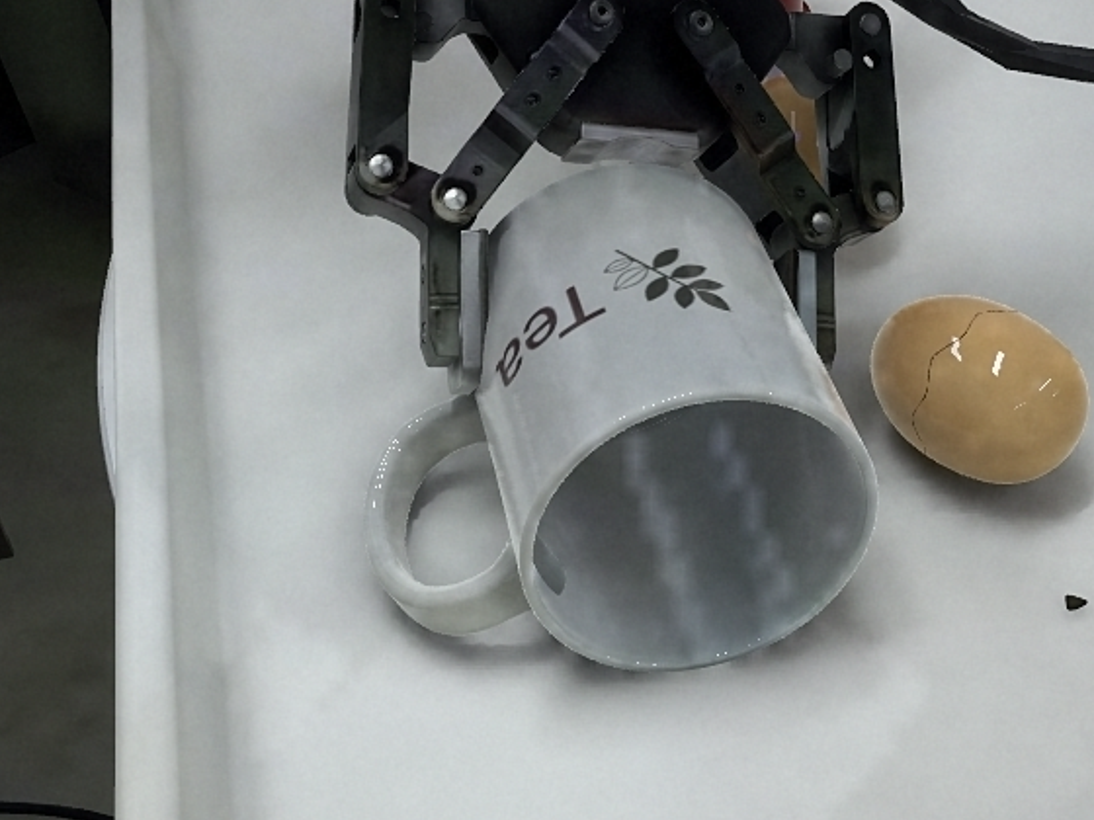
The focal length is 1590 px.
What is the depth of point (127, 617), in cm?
35.1
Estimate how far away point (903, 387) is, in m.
0.415
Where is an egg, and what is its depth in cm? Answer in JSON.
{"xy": [926, 334], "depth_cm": 41.2}
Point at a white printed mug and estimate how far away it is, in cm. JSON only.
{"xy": [694, 475], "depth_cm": 42.0}
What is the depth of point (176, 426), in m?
0.414
